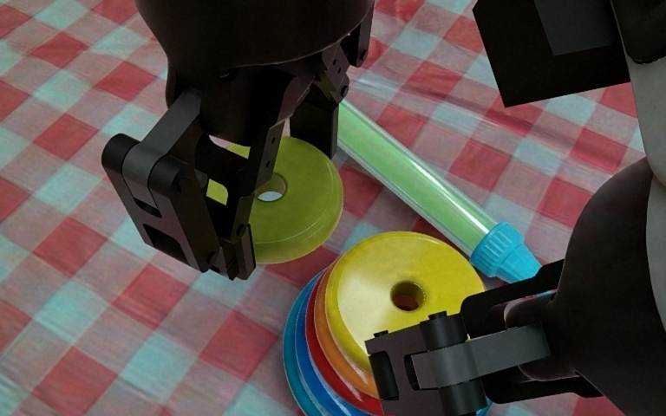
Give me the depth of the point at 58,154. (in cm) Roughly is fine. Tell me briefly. That's 44 centimetres.
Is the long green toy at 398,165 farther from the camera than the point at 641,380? Yes
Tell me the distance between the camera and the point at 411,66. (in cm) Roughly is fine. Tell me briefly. Looks like 49 centimetres.
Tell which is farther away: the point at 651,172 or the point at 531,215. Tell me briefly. Probably the point at 531,215.
